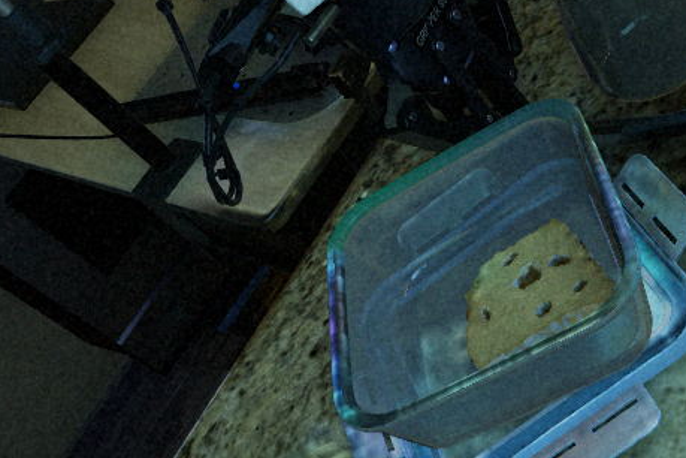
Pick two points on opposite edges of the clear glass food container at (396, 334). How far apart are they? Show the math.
Actual span ≈ 16.5 cm
Opposite edges: (330, 349), (625, 215)
Span in the image = √((625 - 330)² + (349 - 215)²) = 324 px
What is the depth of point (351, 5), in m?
0.476
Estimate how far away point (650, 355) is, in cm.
42.7
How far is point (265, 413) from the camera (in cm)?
57.2
